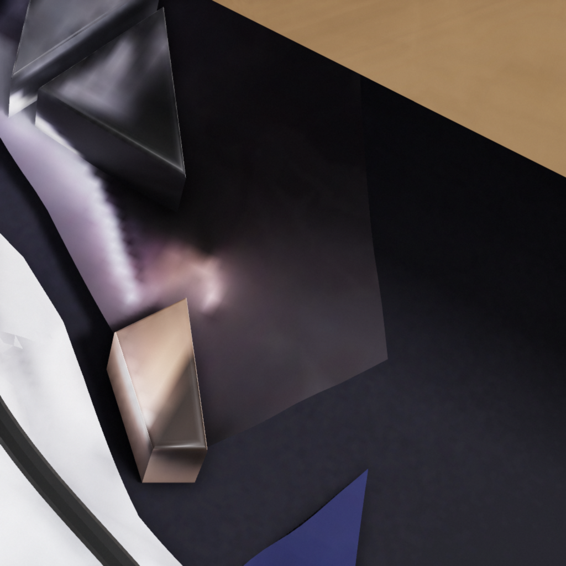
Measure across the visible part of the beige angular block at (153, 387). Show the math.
Actual span ~ 4.6 cm
Endpoints: (144, 317), (167, 482)
Span in pixels = sqrt((167 - 144)**2 + (482 - 317)**2) = 167 px
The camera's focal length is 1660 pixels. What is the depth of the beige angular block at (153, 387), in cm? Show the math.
Distance = focal length * actual span / span in pixels = 1660 * 4.6 / 167 = 45.7 cm
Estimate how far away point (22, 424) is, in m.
0.42
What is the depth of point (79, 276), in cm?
48.1
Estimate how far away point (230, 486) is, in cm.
46.2
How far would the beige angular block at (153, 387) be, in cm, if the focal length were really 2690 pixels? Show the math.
Distance = focal length * actual span / span in pixels = 2690 * 4.6 / 167 = 74.1 cm
